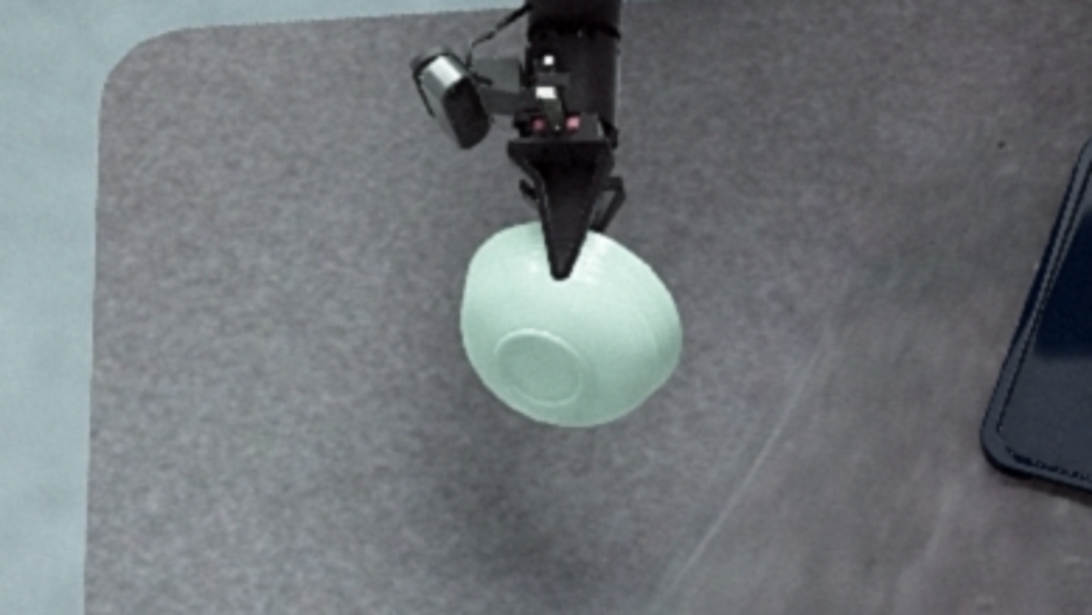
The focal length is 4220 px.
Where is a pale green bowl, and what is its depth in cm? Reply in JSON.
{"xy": [582, 332], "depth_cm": 246.7}
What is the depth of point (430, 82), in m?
2.490
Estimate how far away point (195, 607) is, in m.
2.621
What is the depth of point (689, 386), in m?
2.676
